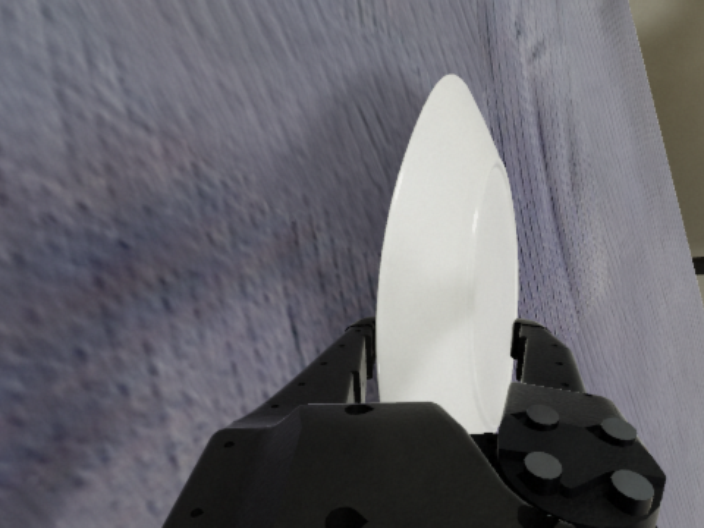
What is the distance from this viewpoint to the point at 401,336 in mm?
130

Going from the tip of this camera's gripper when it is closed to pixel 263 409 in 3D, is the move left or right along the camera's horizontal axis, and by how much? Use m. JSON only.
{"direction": "left", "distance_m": 0.040}

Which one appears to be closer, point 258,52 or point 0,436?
point 0,436

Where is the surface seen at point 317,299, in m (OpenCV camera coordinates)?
(-0.017, 0.018, 0.226)

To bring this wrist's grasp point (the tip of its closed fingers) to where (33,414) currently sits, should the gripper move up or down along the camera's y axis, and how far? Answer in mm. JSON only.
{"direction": "down", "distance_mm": 30}

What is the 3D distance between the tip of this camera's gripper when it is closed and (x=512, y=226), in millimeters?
144

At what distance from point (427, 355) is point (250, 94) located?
0.15m

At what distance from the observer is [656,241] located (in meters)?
0.53

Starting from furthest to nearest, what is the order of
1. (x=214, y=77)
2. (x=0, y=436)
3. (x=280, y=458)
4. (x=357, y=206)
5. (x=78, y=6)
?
(x=357, y=206) → (x=214, y=77) → (x=78, y=6) → (x=0, y=436) → (x=280, y=458)

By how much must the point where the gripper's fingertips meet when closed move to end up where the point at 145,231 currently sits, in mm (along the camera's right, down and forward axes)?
(-103, -33, 40)

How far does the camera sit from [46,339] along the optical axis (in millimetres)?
161

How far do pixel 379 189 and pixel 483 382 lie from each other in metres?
0.12

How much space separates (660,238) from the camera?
53.7 cm

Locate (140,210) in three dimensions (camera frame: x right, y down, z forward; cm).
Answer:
(-8.2, -2.1, 18.1)

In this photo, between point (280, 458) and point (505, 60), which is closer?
point (280, 458)

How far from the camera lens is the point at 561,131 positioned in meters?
0.39

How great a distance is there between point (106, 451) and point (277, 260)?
99 mm

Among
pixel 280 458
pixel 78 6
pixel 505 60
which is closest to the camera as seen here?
pixel 280 458

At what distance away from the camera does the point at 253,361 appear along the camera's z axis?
20.4 centimetres

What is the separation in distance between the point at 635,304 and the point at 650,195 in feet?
0.49

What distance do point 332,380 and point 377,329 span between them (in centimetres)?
2.8

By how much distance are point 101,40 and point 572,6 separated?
17.11 inches

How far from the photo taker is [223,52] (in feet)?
0.67

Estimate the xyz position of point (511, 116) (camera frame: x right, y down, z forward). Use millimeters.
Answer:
(127, -117, 343)

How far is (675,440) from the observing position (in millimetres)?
524

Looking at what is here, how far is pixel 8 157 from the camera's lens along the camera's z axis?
0.16 m

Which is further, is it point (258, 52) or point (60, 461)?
point (258, 52)
